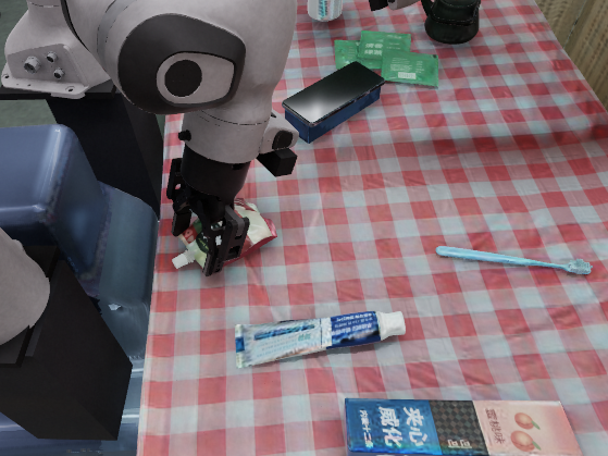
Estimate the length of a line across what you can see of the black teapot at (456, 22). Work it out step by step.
Real size ≈ 9.4 cm
Endpoints: (425, 22), (479, 22)
Size in the image = 479 - 425 = 54 px
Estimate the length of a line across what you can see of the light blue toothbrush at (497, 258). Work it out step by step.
Real size ≈ 18.4 cm
Endpoints: (437, 253), (591, 267)
Size in the image = sqrt((591 - 437)^2 + (267 - 253)^2) = 155 px
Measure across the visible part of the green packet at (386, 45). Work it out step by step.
Real size ≈ 9.0 cm
Endpoints: (360, 44), (409, 47)
Size in the image = sqrt((409 - 360)^2 + (47 - 44)^2) = 49 px
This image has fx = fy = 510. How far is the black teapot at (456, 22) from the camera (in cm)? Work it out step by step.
Depth = focal length * real size / size in the image = 510 * 9.4 / 54 = 88.8 cm
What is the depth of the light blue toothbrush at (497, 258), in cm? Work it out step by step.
Depth = focal length * real size / size in the image = 510 * 18.4 / 155 = 60.5 cm
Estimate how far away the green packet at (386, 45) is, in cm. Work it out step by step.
Depth = focal length * real size / size in the image = 510 * 9.0 / 49 = 93.7 cm
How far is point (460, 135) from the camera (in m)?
0.796
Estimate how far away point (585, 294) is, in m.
0.624
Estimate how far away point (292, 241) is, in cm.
69.0
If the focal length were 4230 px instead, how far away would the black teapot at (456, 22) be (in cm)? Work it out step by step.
Depth = focal length * real size / size in the image = 4230 * 9.4 / 54 = 736.3 cm
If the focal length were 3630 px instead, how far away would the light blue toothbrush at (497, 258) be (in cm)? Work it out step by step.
Depth = focal length * real size / size in the image = 3630 * 18.4 / 155 = 430.9 cm
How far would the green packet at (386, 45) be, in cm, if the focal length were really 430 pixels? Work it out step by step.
Depth = focal length * real size / size in the image = 430 * 9.0 / 49 = 79.0 cm
